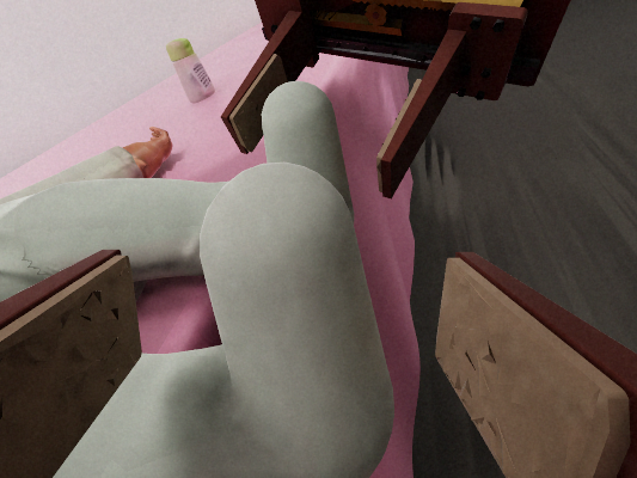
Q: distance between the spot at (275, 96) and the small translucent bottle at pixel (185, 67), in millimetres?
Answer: Roughly 567mm
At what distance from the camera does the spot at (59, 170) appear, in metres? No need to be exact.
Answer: Roughly 0.59m
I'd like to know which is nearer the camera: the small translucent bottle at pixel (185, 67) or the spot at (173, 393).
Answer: The spot at (173, 393)
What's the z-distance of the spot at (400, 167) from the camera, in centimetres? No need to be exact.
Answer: Roughly 14cm
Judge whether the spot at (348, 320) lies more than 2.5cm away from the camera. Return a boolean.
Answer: True
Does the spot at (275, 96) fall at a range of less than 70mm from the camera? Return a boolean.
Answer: False
